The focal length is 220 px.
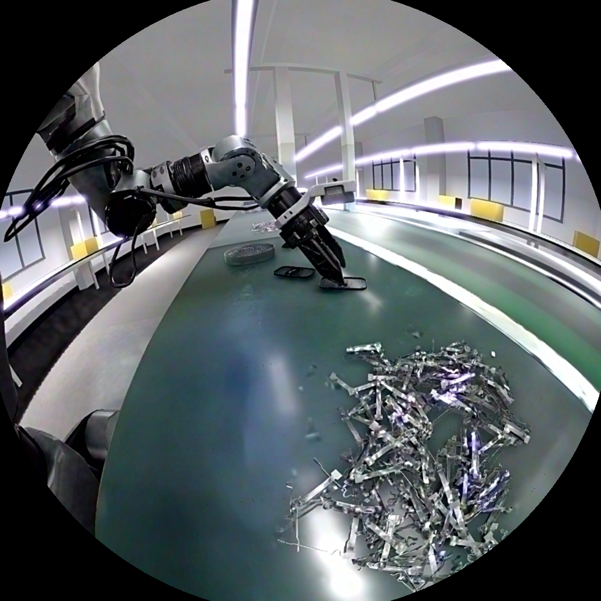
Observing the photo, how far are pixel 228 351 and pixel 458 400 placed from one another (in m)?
0.20

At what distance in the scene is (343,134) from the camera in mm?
1188

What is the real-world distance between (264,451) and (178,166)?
27.4 centimetres

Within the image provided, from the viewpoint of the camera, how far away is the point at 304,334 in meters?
0.21

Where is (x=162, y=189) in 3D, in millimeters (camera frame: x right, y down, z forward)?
(-149, -120, 179)

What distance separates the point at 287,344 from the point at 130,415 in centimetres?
16.1

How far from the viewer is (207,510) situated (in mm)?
70

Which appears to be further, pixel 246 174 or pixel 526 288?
pixel 526 288

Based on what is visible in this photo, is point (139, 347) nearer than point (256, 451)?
No

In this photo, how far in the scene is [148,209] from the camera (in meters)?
0.18

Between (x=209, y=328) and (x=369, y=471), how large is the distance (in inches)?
8.42

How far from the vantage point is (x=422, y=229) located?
0.77 metres

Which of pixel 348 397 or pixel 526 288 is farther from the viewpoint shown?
pixel 526 288

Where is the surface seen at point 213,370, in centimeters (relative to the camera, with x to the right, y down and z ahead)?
(-7.7, 6.2, 17.4)

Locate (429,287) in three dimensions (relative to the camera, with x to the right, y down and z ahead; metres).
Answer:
(0.195, -0.019, 0.285)

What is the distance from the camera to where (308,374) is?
6.57 inches

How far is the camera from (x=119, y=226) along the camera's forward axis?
16.9 centimetres

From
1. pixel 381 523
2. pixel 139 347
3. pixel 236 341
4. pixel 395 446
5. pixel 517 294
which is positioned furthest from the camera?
pixel 139 347

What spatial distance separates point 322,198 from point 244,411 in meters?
0.24

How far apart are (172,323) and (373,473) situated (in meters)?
0.27

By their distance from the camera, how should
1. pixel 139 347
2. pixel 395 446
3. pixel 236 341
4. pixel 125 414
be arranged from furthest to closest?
pixel 139 347, pixel 236 341, pixel 125 414, pixel 395 446

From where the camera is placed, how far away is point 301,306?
266mm

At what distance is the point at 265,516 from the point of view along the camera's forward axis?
0.233 ft
